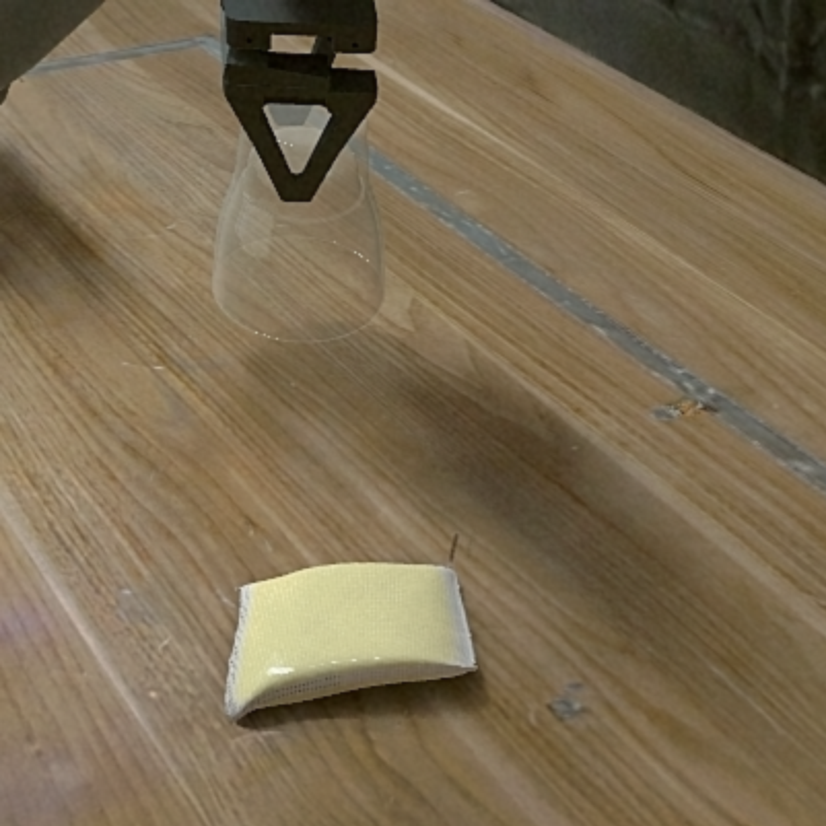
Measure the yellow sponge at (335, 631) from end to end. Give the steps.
Real size ≈ 10.3 cm
Endpoints: (233, 652), (463, 605)
Size in the image = sqrt((463 - 233)^2 + (652 - 605)^2) = 235 px
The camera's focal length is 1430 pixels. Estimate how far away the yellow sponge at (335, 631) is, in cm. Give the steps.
Distance = focal length * real size / size in the image = 1430 * 10.3 / 235 = 62.7 cm
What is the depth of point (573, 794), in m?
0.564
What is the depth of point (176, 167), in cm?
98.1
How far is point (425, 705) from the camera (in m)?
0.596
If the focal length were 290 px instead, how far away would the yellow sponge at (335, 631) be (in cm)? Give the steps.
Distance = focal length * real size / size in the image = 290 * 10.3 / 235 = 12.7 cm
